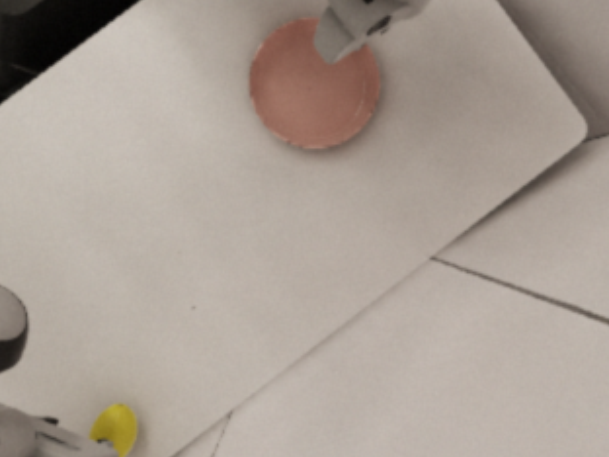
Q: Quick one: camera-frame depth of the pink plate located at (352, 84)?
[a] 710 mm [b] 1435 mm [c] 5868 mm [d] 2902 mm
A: a
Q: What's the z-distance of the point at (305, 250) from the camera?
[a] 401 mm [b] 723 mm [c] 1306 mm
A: b
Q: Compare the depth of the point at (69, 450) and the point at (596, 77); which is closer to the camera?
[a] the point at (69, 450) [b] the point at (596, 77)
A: a
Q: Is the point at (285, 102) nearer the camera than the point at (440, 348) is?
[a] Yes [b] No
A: b
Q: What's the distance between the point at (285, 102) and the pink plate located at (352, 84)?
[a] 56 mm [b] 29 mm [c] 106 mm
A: c
